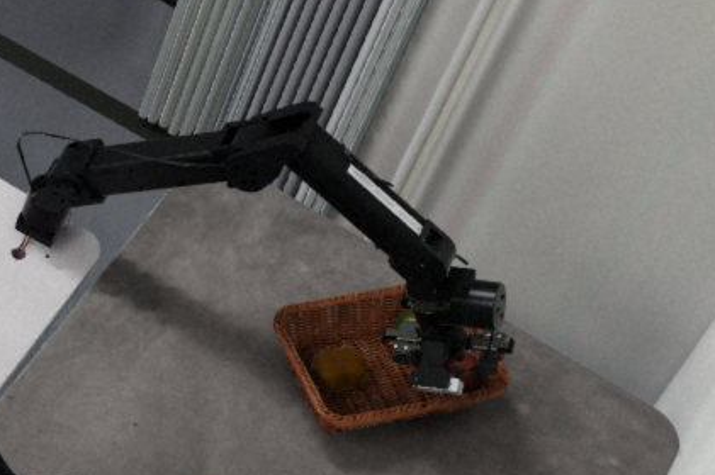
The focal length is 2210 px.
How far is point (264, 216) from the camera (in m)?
3.073
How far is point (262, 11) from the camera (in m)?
3.884
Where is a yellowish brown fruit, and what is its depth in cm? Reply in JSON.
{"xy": [326, 368], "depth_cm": 286.1}
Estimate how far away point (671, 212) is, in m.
3.564
